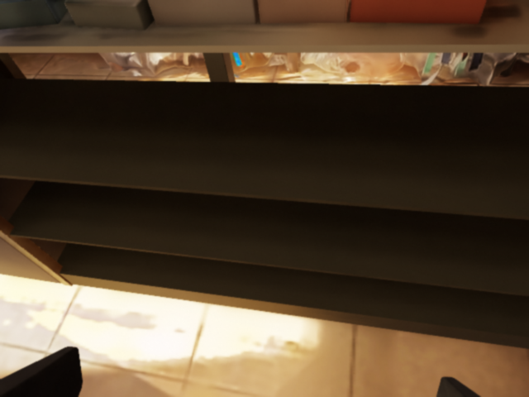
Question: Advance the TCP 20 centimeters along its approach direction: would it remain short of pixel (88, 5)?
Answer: yep

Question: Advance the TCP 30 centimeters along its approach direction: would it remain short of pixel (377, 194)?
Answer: yep

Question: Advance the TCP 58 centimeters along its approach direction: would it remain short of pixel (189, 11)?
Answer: nope

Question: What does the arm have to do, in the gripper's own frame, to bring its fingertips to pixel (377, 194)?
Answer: right 13.2 centimeters; down 7.5 centimeters; forward 38.7 centimeters

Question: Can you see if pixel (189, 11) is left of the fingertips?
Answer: yep

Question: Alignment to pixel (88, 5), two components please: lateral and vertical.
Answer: left 18.3 centimeters; up 13.9 centimeters

